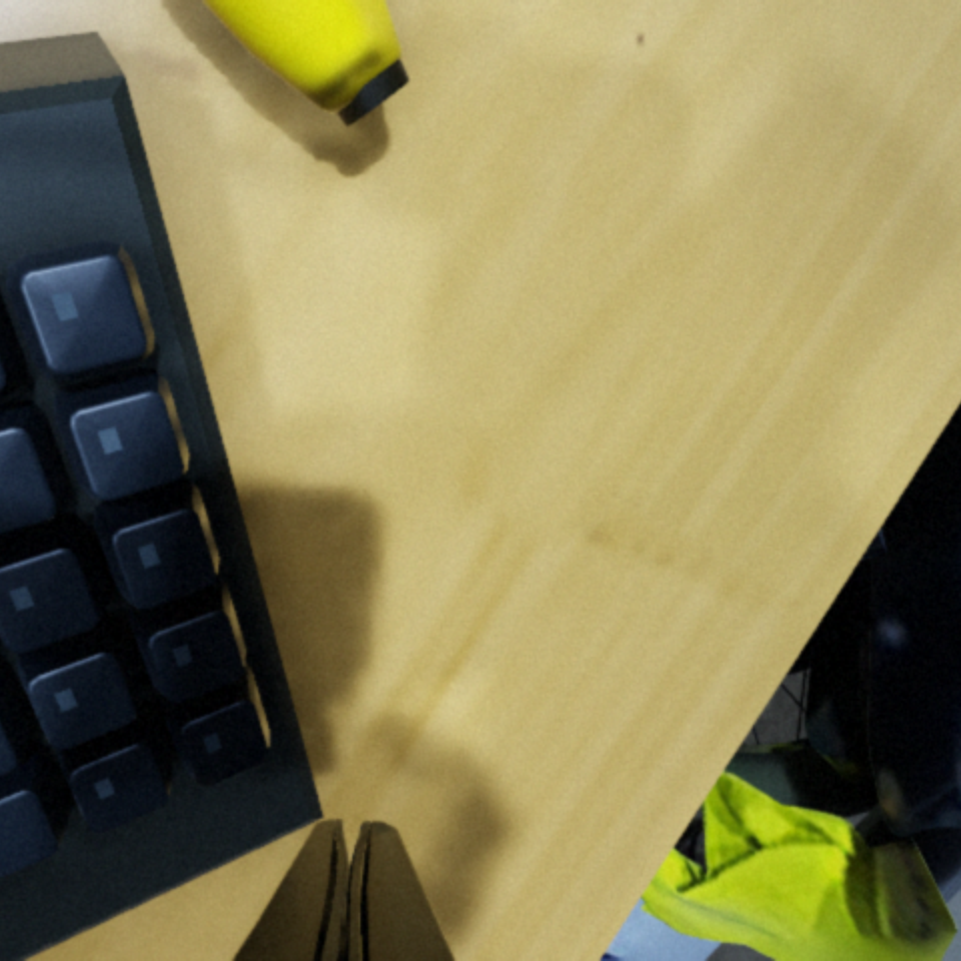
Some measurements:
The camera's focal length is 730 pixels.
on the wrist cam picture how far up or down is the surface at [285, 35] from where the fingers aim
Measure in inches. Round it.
up by 4
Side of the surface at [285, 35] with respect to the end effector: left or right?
left
